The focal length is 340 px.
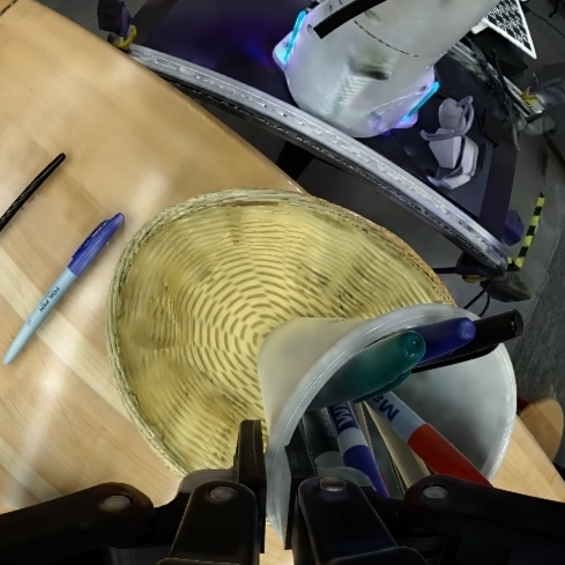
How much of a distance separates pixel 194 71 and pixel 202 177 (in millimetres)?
176

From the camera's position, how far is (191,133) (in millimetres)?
214

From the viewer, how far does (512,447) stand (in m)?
0.268

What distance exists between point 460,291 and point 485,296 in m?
0.163

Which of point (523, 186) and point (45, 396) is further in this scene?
point (523, 186)

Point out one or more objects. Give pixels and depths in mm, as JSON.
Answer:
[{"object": "black pen", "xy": [57, 161], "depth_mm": 191}]

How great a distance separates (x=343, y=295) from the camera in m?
0.221

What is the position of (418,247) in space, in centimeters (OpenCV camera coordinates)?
(54.7, -13.7, 126.8)

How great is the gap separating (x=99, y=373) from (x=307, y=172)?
3.653 feet

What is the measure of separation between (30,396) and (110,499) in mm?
223

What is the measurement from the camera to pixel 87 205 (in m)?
0.201

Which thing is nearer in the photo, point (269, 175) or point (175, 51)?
point (269, 175)

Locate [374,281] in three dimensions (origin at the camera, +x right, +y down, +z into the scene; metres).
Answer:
(0.055, -0.001, 0.194)

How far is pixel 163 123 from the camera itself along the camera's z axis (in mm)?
211

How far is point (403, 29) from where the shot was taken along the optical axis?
0.179 meters

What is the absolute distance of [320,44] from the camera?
0.820 ft

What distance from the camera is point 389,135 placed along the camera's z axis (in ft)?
1.174
